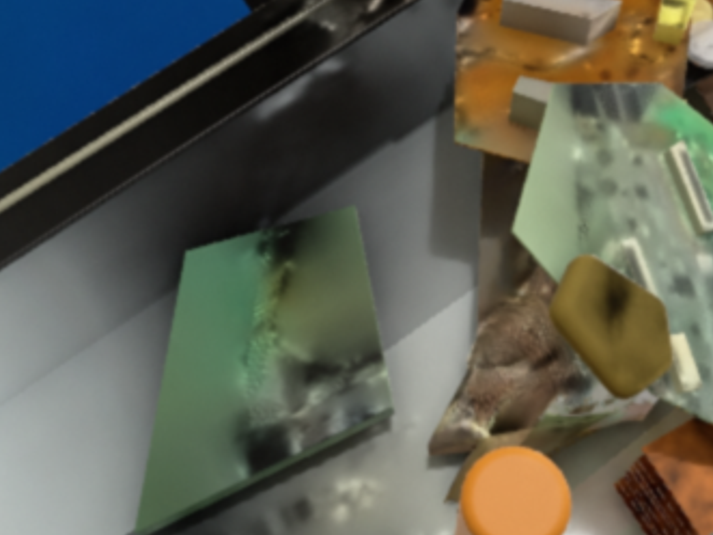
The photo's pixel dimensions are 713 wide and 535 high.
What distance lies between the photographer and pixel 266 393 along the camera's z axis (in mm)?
510

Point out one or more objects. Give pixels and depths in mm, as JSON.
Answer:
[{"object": "olive-brown block", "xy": [606, 296], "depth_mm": 376}]

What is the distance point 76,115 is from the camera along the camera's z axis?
1086 millimetres

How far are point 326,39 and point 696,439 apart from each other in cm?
29.9

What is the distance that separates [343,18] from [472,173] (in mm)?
116

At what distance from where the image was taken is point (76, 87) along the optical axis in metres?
1.099

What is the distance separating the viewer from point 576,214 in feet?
1.308

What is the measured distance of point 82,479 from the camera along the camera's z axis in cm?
52.7

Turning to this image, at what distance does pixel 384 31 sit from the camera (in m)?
0.578

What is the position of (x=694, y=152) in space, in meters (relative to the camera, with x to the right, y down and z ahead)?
(0.147, -0.050, 0.435)

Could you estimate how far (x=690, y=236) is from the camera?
416mm

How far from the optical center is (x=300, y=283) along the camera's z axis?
20.86 inches

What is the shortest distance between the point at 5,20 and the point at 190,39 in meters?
0.217

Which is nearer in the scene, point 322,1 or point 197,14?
point 322,1

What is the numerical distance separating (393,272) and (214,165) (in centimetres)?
11.6

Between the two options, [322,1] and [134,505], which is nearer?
[134,505]

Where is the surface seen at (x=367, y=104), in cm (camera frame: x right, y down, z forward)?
(0.6, -9.3, 57.8)

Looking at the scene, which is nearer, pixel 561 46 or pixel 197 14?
pixel 561 46
